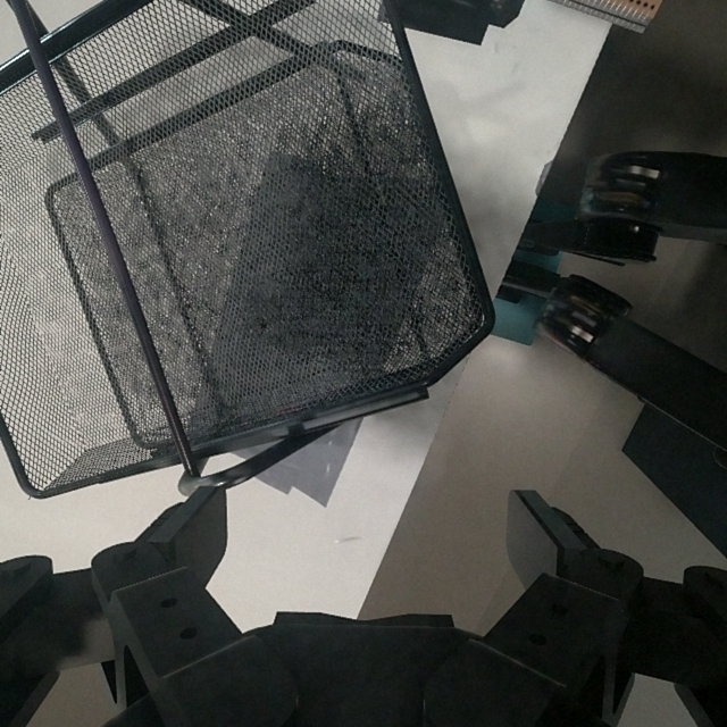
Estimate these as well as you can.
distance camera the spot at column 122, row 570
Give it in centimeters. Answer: 9.3 cm
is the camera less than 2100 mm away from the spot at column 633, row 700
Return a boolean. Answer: true
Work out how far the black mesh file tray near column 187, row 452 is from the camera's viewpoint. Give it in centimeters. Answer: 26.5 cm
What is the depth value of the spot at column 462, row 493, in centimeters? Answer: 124.5 cm
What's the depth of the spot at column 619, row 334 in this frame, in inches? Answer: 23.8 in
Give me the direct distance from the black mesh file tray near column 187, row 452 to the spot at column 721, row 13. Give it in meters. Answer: 1.354 m
